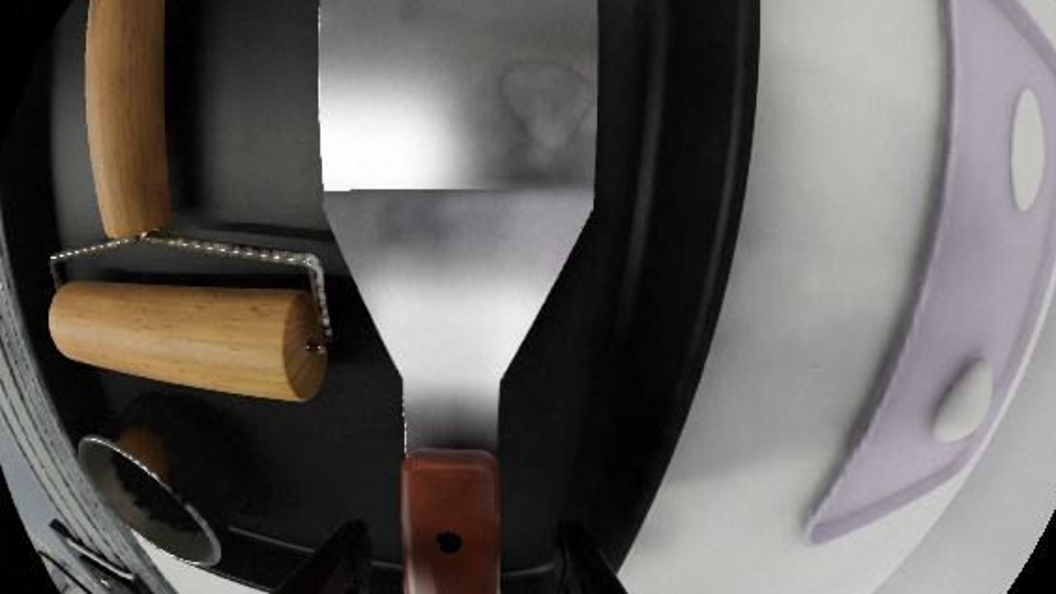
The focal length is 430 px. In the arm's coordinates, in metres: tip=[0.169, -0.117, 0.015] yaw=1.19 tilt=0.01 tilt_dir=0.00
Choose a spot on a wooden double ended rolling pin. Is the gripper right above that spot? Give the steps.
Wooden double ended rolling pin: at (278, 355)
Spot straight below the gripper: (468, 434)
Gap right in the image: about -0.042 m
Gap up in the image: about 0.045 m
Image right, in the arm's axes = (cos(yaw), sin(yaw)) = (cos(1.19), sin(1.19)) = (0.372, 0.928)
Image up, in the arm's axes = (-sin(yaw), cos(yaw)) = (-0.928, 0.372)
Move = gap right * image right + gap up * image up = -0.042 * (0.372, 0.928) + 0.045 * (-0.928, 0.372) = (-0.057, -0.022) m
Goal = tip + move = (0.169, -0.117) + (-0.057, -0.022) = (0.112, -0.139) m
Length of the move = sqrt((-0.057)^2 + (-0.022)^2) = 0.061 m
Lined up (within 0.02 m)? 0.061 >= 0.02, so no
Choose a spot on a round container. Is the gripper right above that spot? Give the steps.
Round container: at (175, 478)
Spot straight below the gripper: (468, 434)
Gap right in the image: about -0.098 m
Gap up in the image: about -0.010 m
Image right, in the arm's axes = (cos(yaw), sin(yaw)) = (cos(1.19), sin(1.19)) = (0.372, 0.928)
Image up, in the arm's axes = (-sin(yaw), cos(yaw)) = (-0.928, 0.372)
Move = gap right * image right + gap up * image up = -0.098 * (0.372, 0.928) + (-0.010) * (-0.928, 0.372) = (-0.027, -0.095) m
Goal = tip + move = (0.169, -0.117) + (-0.027, -0.095) = (0.142, -0.212) m
Length of the move = sqrt((-0.027)^2 + (-0.095)^2) = 0.099 m
Lined up (within 0.02 m)? 0.099 >= 0.02, so no
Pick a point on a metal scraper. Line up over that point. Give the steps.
Metal scraper: at (433, 90)
Spot straight below the gripper: (468, 434)
Gap right in the image: about -0.006 m
Gap up in the image: about 0.101 m
Image right, in the arm's axes = (cos(yaw), sin(yaw)) = (cos(1.19), sin(1.19)) = (0.372, 0.928)
Image up, in the arm's axes = (-sin(yaw), cos(yaw)) = (-0.928, 0.372)
Move = gap right * image right + gap up * image up = -0.006 * (0.372, 0.928) + 0.101 * (-0.928, 0.372) = (-0.096, 0.032) m
Goal = tip + move = (0.169, -0.117) + (-0.096, 0.032) = (0.073, -0.085) m
Length of the move = sqrt((-0.096)^2 + 0.032^2) = 0.101 m
Lined up to begin with (within 0.02 m)? 0.101 >= 0.02, so no
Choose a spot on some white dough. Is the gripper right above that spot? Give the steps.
White dough: at (944, 411)
Spot straight below the gripper: (468, 434)
Gap right in the image: about 0.255 m
Gap up in the image: about -0.029 m (measured in the arm's xy plane; from this camera angle, the point appears above the landing spot)
Image right, in the arm's axes = (cos(yaw), sin(yaw)) = (cos(1.19), sin(1.19)) = (0.372, 0.928)
Image up, in the arm's axes = (-sin(yaw), cos(yaw)) = (-0.928, 0.372)
Move = gap right * image right + gap up * image up = 0.255 * (0.372, 0.928) + (-0.029) * (-0.928, 0.372) = (0.122, 0.226) m
Goal = tip + move = (0.169, -0.117) + (0.122, 0.226) = (0.291, 0.109) m
Length of the move = sqrt(0.122^2 + 0.226^2) = 0.257 m
Lined up (within 0.02 m)? 0.257 >= 0.02, so no
